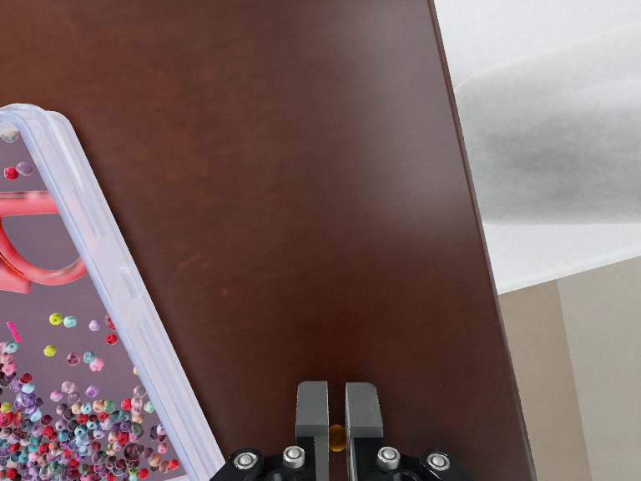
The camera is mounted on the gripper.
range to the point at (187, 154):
11.6 cm
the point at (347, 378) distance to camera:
13.3 cm
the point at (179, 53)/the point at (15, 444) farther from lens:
The point at (15, 444)
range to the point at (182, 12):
10.7 cm
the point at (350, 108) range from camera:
11.3 cm
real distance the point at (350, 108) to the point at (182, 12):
4.6 cm
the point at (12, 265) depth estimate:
11.7 cm
